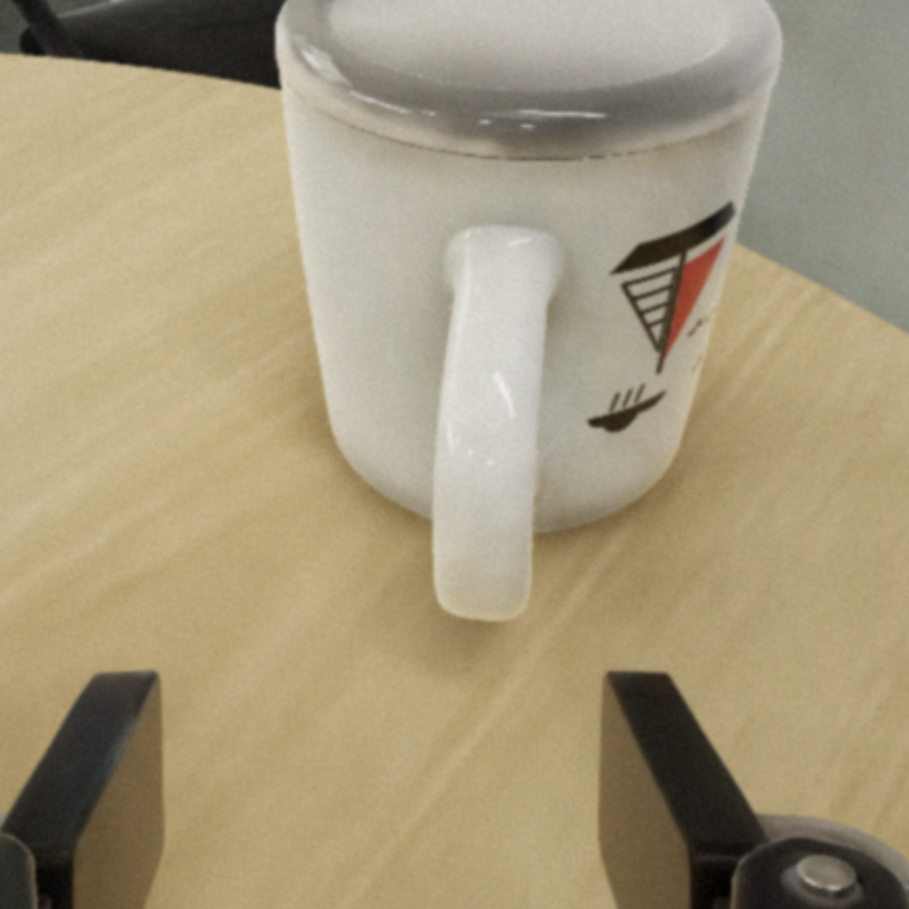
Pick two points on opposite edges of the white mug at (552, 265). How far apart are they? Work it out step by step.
Real span ≈ 8.6 cm
Opposite edges: (308, 297), (733, 243)
Span in the image = sqrt((733 - 308)^2 + (297 - 243)^2) = 428 px
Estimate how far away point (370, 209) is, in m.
0.210
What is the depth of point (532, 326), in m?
0.191
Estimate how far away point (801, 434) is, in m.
0.278
